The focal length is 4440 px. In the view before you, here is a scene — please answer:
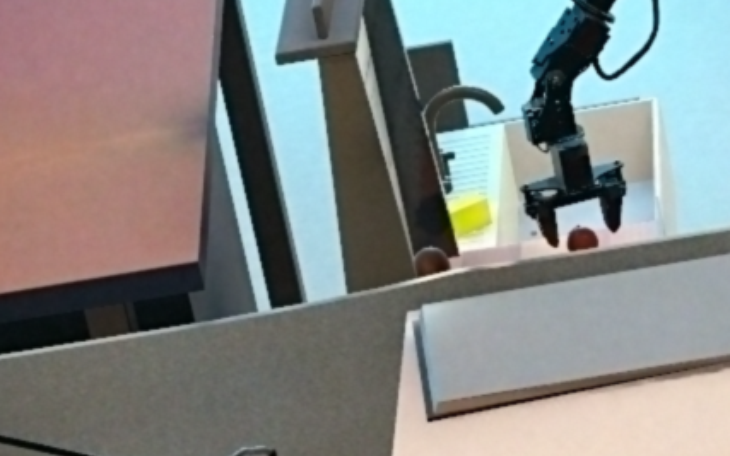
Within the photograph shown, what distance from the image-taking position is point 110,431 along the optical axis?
4.019 m

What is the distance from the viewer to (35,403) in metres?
4.006

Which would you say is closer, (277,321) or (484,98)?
(277,321)

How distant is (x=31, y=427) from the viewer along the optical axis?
4.019 m

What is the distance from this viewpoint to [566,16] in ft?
13.716

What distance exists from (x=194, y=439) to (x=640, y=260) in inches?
17.44

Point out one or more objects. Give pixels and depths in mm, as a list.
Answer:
- grey rectangular slab [448, 335]: 3819 mm

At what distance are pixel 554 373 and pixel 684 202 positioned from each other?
2192 millimetres

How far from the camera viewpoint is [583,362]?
3.712 meters

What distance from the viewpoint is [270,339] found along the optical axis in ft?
13.009

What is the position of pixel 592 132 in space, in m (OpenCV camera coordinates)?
(0.244, -0.103, 4.757)

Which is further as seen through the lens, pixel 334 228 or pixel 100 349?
pixel 334 228

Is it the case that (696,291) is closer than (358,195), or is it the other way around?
(696,291)

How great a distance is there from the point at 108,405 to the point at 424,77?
0.861 meters

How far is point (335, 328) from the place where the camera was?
395.8cm

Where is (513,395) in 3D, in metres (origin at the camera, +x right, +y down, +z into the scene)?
(0.124, 0.139, 3.692)

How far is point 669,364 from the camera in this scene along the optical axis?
367.6 cm

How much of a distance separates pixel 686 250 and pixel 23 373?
1.989ft
